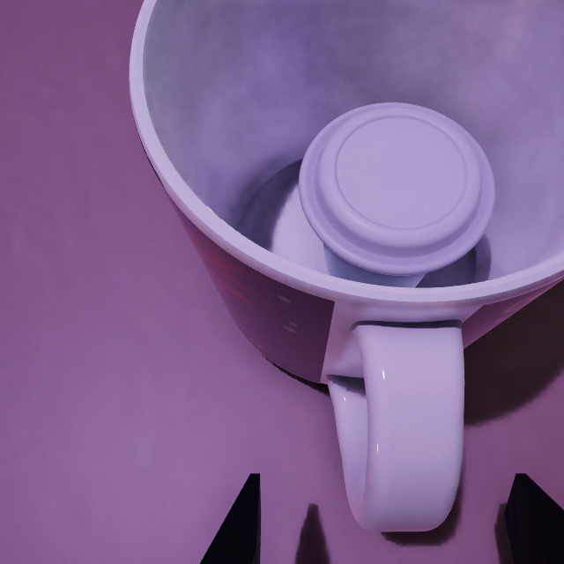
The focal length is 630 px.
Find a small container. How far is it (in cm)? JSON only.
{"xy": [387, 224], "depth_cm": 11.5}
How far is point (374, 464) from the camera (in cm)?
8.1
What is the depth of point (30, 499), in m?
0.14
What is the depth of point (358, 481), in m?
0.11
